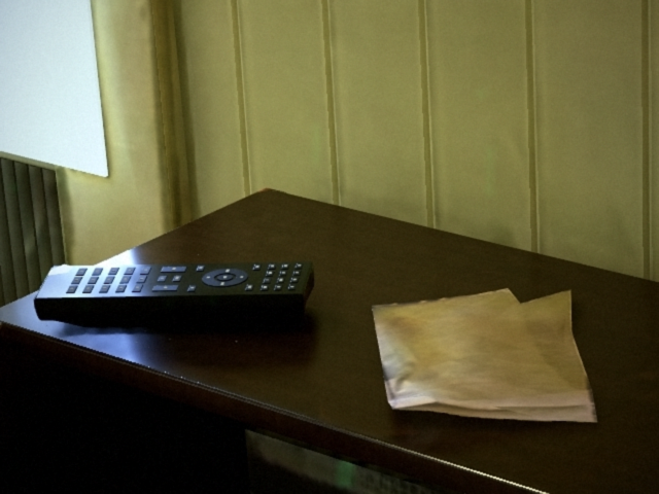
- the crumpled beige paper @ [496, 378] to the black remote control @ [73, 293] straight line: 26 centimeters
- the black remote control @ [73, 293] z distance from camera: 144 centimeters
- 3D distance between the spot at [264, 479] and the spot at [395, 484]: 11 centimeters
- distance from the spot at [252, 418] to the spot at [78, 388]: 21 centimeters
